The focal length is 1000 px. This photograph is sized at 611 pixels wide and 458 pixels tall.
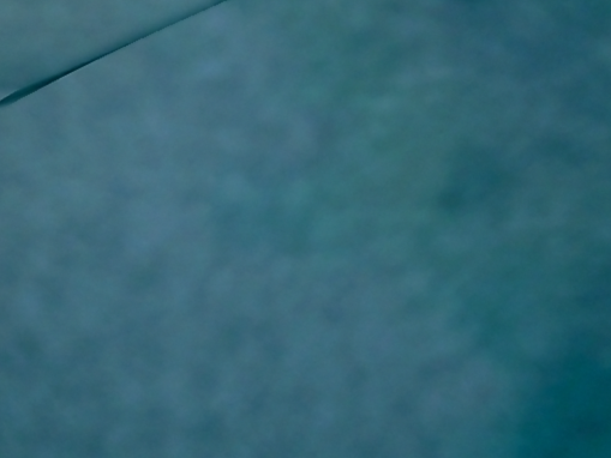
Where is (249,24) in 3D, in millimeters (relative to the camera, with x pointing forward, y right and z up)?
(54, -3, 11)

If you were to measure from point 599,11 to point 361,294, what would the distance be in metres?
0.023

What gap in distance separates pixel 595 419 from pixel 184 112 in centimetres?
2.8

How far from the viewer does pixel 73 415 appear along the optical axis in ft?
0.159

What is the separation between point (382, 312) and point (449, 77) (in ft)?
0.045

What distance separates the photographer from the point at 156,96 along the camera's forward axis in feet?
0.168

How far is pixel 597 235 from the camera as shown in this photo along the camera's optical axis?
5.6 cm

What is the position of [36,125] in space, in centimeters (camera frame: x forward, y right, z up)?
(5.0, -1.4, 0.5)

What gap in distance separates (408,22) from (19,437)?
31mm

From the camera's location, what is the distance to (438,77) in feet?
0.184

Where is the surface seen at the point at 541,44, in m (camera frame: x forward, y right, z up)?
(0.058, 0.013, 0.010)

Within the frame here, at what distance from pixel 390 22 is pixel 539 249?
0.015 meters

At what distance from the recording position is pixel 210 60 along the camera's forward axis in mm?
53

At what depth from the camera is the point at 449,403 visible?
0.175 feet

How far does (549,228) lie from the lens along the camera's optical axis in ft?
0.183

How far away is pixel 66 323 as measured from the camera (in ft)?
0.159

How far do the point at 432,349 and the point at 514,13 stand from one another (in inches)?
0.79

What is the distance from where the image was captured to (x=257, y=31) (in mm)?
54
